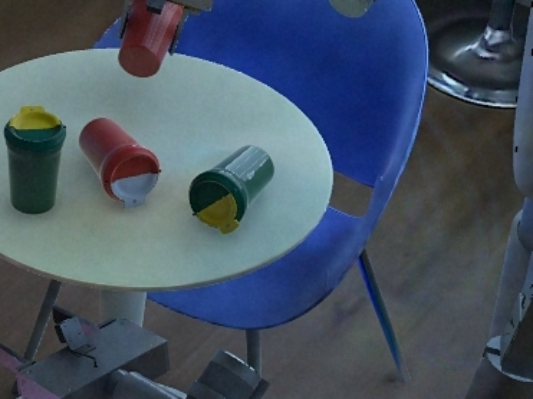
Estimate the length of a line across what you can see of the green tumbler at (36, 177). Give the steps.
Physical size ≈ 7.2 cm
Endpoints: (8, 176), (58, 179)
Size in the image = √((58 - 8)² + (179 - 176)²) = 50 px
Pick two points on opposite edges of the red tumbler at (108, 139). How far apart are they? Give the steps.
Physical size ≈ 6.9 cm
Endpoints: (87, 159), (121, 128)
Size in the image = √((121 - 87)² + (159 - 128)²) = 46 px
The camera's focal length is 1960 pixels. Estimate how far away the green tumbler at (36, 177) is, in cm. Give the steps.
Distance from the camera = focal length · physical size / size in the image = 1960 · 7.2 / 50 = 282.2 cm
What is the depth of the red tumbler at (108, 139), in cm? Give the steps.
Distance from the camera = focal length · physical size / size in the image = 1960 · 6.9 / 46 = 294.0 cm
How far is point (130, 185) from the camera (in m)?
2.833
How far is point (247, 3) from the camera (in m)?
3.355
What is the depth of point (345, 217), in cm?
327.4
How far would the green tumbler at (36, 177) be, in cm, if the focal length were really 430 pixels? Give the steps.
Distance from the camera = focal length · physical size / size in the image = 430 · 7.2 / 50 = 61.9 cm
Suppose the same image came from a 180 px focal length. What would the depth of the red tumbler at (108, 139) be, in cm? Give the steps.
Distance from the camera = focal length · physical size / size in the image = 180 · 6.9 / 46 = 27.0 cm
